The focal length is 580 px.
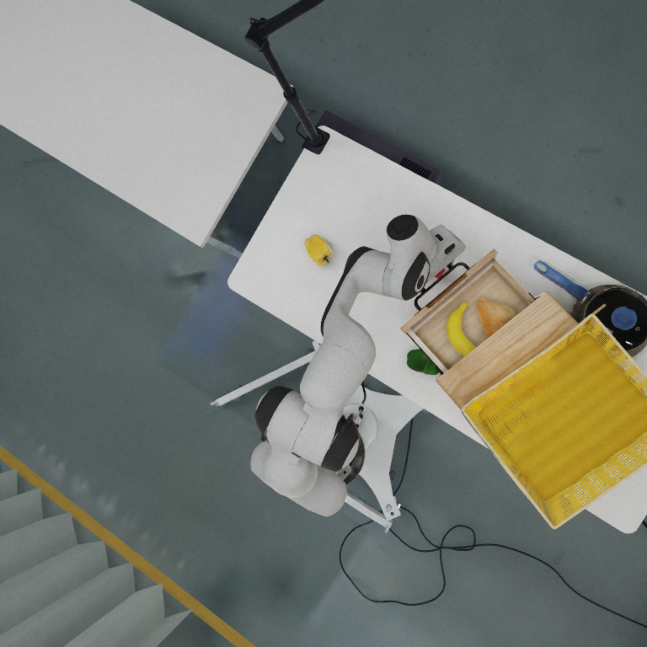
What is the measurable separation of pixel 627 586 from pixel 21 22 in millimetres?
3112

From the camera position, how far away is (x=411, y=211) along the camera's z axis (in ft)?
5.83

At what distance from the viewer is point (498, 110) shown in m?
2.48

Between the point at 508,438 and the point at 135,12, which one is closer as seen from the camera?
the point at 508,438

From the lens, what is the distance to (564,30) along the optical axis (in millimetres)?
2446

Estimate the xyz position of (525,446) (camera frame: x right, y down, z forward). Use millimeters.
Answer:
(469, 287, 1352)

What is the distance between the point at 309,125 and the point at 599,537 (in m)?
1.92

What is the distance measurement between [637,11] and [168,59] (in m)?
1.91

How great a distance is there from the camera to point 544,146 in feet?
7.99

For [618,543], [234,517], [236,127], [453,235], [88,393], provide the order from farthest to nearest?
1. [88,393]
2. [234,517]
3. [618,543]
4. [236,127]
5. [453,235]

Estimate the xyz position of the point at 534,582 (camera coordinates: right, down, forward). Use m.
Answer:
(0.851, 1.045, 2.345)

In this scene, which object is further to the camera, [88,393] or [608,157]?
[88,393]

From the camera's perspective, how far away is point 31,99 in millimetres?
2062

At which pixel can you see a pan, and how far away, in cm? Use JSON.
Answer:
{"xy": [572, 287], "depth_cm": 157.9}

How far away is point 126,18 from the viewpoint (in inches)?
79.00

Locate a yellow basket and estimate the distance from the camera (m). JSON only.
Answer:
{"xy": [577, 393], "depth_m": 1.336}

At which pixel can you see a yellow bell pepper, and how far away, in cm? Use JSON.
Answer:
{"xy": [319, 244], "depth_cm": 176.1}

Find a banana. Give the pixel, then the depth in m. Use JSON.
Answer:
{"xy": [454, 320], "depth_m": 1.493}

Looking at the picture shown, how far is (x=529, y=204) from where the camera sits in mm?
2433

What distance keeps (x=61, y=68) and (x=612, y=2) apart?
2.20 metres

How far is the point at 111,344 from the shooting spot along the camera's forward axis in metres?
2.77
